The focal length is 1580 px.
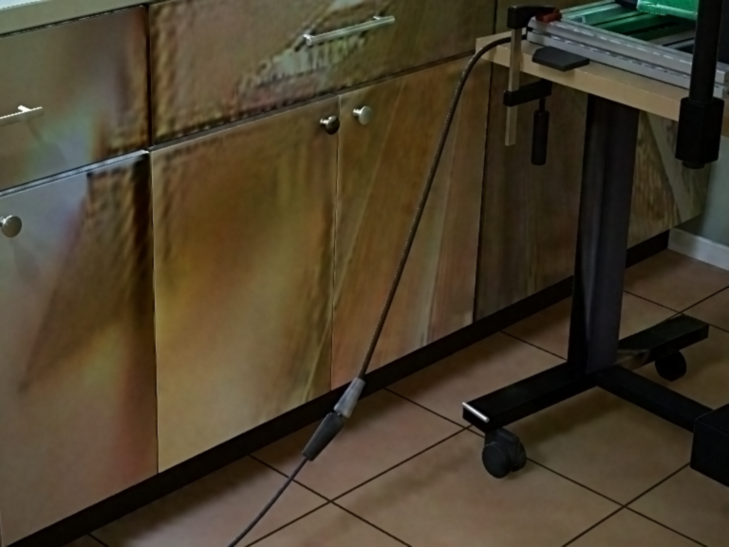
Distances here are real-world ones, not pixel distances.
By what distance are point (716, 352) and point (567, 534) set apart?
77.5 centimetres

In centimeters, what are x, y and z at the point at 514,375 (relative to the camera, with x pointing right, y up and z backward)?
(29.6, -20.2, -313.8)

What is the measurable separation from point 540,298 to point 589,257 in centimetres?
55.9

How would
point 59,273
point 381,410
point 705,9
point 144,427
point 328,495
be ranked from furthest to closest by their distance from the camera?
1. point 381,410
2. point 328,495
3. point 144,427
4. point 59,273
5. point 705,9

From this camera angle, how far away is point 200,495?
2.710m

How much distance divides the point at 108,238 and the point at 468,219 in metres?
0.862

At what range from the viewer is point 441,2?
2694mm

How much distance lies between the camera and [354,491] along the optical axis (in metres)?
2.738

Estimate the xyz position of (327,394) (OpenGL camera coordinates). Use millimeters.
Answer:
(-68, -225, -2949)

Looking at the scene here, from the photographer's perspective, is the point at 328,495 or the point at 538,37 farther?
the point at 328,495

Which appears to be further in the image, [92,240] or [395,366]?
[395,366]

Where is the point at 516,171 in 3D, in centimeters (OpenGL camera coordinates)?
(29.1, 19.5, -302.1)

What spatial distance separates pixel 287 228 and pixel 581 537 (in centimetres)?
71.0

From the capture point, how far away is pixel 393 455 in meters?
2.850

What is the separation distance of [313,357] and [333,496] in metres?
0.241

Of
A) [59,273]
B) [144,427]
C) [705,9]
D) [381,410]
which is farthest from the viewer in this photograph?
[381,410]

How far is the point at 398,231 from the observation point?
280.8cm

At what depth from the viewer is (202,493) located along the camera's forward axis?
271.5 centimetres

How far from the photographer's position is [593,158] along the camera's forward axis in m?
2.770

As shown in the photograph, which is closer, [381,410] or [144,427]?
[144,427]

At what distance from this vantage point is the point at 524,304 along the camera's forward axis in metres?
3.350

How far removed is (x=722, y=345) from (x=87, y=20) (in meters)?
1.672

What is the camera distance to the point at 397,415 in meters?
2.979
